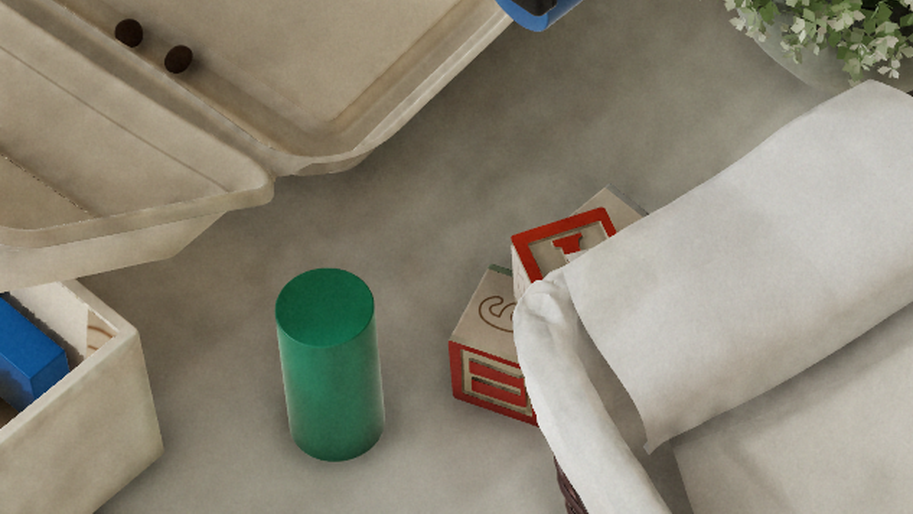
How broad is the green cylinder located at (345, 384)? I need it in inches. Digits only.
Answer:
1
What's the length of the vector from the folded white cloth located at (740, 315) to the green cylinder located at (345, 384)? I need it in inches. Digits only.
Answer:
5
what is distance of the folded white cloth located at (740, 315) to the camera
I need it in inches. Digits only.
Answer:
41
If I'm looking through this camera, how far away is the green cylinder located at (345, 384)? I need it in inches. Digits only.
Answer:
44
